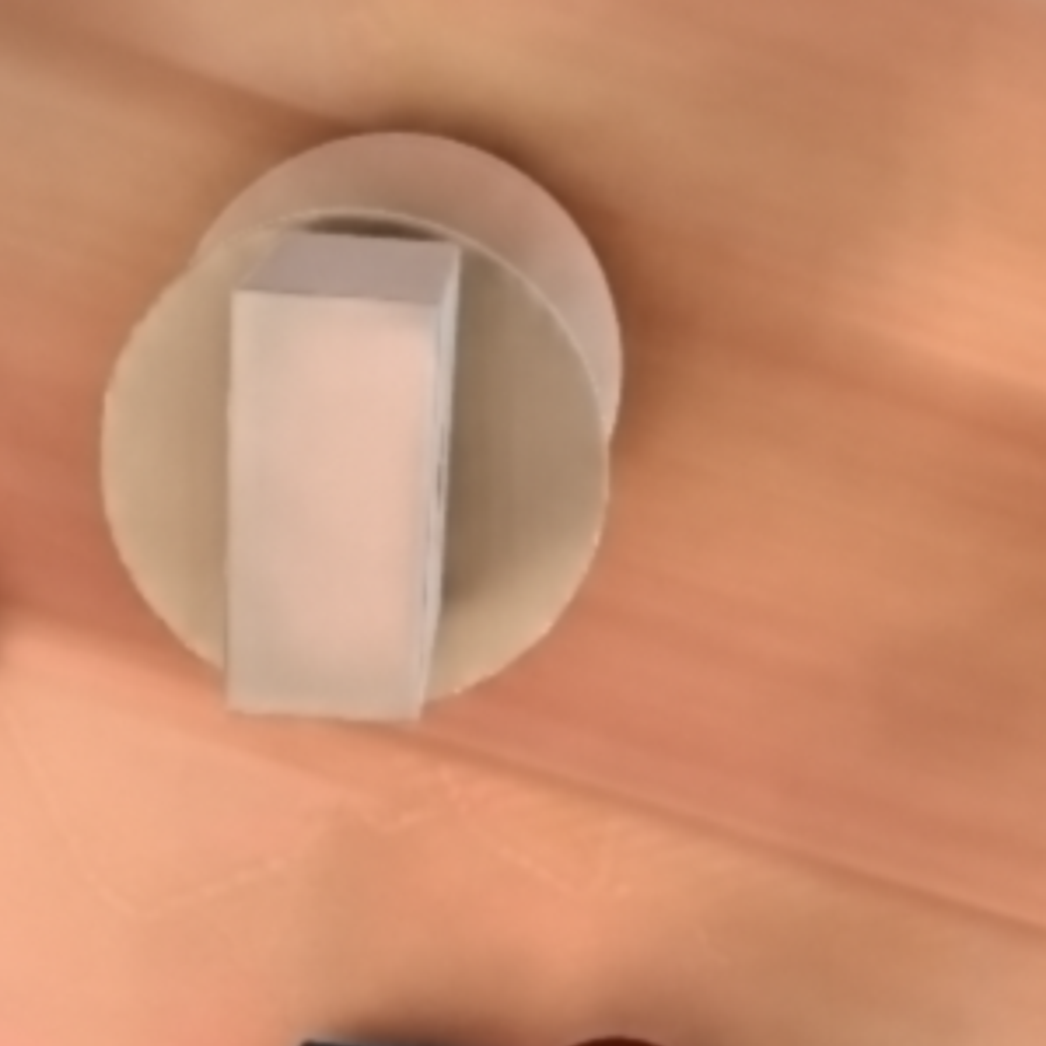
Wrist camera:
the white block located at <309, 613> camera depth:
0.13 metres
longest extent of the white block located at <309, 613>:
0.04 metres
